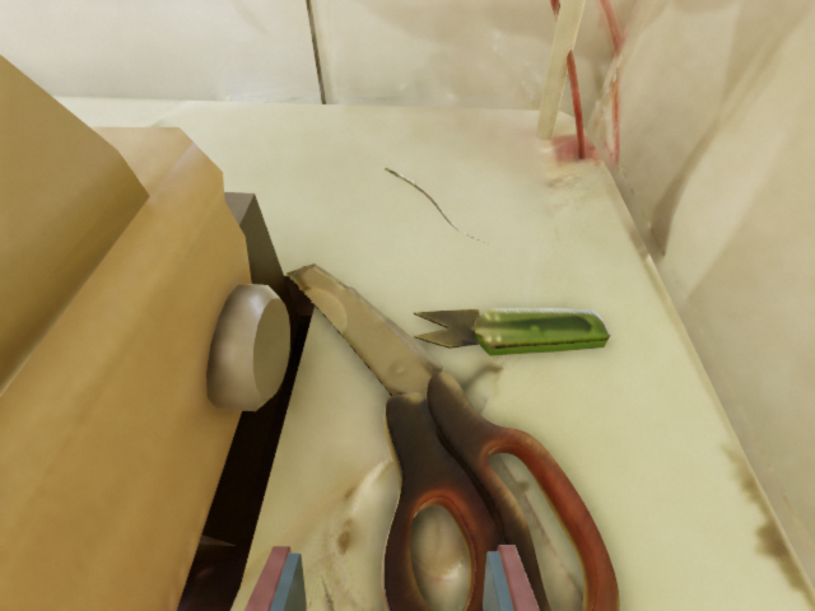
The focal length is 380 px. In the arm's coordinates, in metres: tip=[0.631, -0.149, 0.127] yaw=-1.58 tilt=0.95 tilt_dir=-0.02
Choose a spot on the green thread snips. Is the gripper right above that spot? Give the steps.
Green thread snips: pixel (507, 339)
Going straight down, the gripper lands at: (395, 581)
Error right in the picture ~ 0.059 m
Error up in the picture ~ 0.109 m
Picture right, in the arm's axes = (cos(yaw), sin(yaw)) = (cos(-1.58), sin(-1.58)) = (-0.009, -1.000)
Picture up, in the arm's axes = (-sin(yaw), cos(yaw)) = (1.000, -0.009)
Move = error right * picture right + error up * picture up = 0.059 * (-0.009, -1.000) + 0.109 * (1.000, -0.009) = (0.108, -0.060) m
Goal = tip + move = (0.631, -0.149) + (0.108, -0.060) = (0.739, -0.209) m
Distance to move = sqrt(0.108**2 + (-0.060)**2) = 0.124 m
Lined up (within 0.02 m)? 0.124 >= 0.02, so no
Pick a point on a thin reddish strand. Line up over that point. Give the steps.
Thin reddish strand: pixel (577, 110)
Going straight down, the gripper lands at: (395, 581)
Error right in the picture ~ 0.138 m
Error up in the picture ~ 0.304 m
Picture right, in the arm's axes = (cos(yaw), sin(yaw)) = (cos(-1.58), sin(-1.58)) = (-0.009, -1.000)
Picture up, in the arm's axes = (-sin(yaw), cos(yaw)) = (1.000, -0.009)
Move = error right * picture right + error up * picture up = 0.138 * (-0.009, -1.000) + 0.304 * (1.000, -0.009) = (0.303, -0.141) m
Goal = tip + move = (0.631, -0.149) + (0.303, -0.141) = (0.934, -0.290) m
Distance to move = sqrt(0.303**2 + (-0.141)**2) = 0.334 m
Lined up to begin with (within 0.02 m)? 0.334 >= 0.02, so no
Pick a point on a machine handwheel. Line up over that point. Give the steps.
Machine handwheel: pixel (243, 337)
Going straight down, the gripper lands at: (395, 581)
Error right in the picture ~ -0.061 m
Error up in the picture ~ 0.076 m
Picture right, in the arm's axes = (cos(yaw), sin(yaw)) = (cos(-1.58), sin(-1.58)) = (-0.009, -1.000)
Picture up, in the arm's axes = (-sin(yaw), cos(yaw)) = (1.000, -0.009)
Move = error right * picture right + error up * picture up = -0.061 * (-0.009, -1.000) + 0.076 * (1.000, -0.009) = (0.077, 0.060) m
Goal = tip + move = (0.631, -0.149) + (0.077, 0.060) = (0.708, -0.089) m
Distance to move = sqrt(0.077**2 + 0.060**2) = 0.098 m
Lined up to begin with (within 0.02 m)? 0.098 >= 0.02, so no
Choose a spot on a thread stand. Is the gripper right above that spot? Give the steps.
Thread stand: pixel (562, 42)
Going straight down, the gripper lands at: (395, 581)
Error right in the picture ~ 0.114 m
Error up in the picture ~ 0.317 m
Picture right, in the arm's axes = (cos(yaw), sin(yaw)) = (cos(-1.58), sin(-1.58)) = (-0.009, -1.000)
Picture up, in the arm's axes = (-sin(yaw), cos(yaw)) = (1.000, -0.009)
Move = error right * picture right + error up * picture up = 0.114 * (-0.009, -1.000) + 0.317 * (1.000, -0.009) = (0.316, -0.117) m
Goal = tip + move = (0.631, -0.149) + (0.316, -0.117) = (0.947, -0.266) m
Distance to move = sqrt(0.316**2 + (-0.117)**2) = 0.337 m
Lined up (within 0.02 m)? 0.337 >= 0.02, so no
